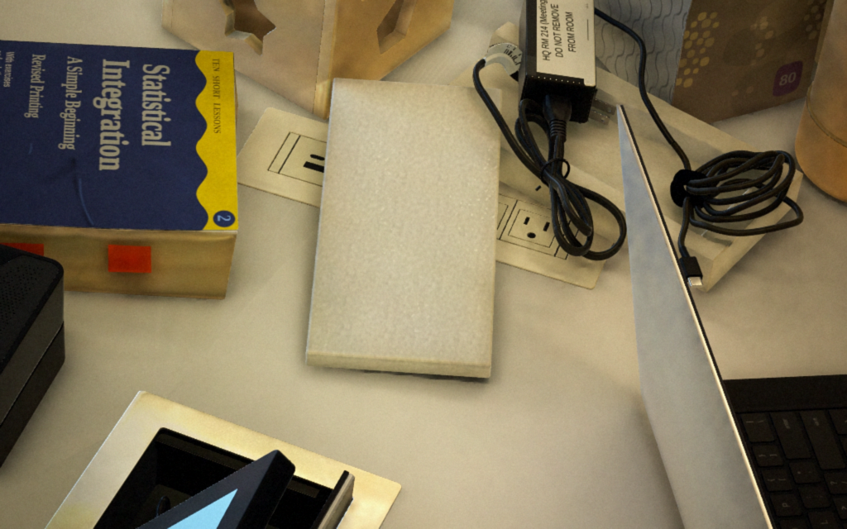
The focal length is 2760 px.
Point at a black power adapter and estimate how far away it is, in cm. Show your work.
Position in the image: (571, 63)
Edge pixels: (518, 71), (596, 71)
Apparent span = 596 - 518 = 78 px
Real span ≈ 5.1 cm
Depth = focal length × real span / apparent span = 2760 × 5.1 / 78 = 180.5 cm
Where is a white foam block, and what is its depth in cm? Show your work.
Position in the image: (430, 190)
Edge pixels: (319, 221), (496, 233)
Apparent span = √((496 - 319)² + (233 - 221)²) = 177 px
Real span ≈ 10.7 cm
Depth = focal length × real span / apparent span = 2760 × 10.7 / 177 = 166.8 cm
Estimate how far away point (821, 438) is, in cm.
158.4
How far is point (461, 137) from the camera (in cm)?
171.3
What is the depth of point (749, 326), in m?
1.67
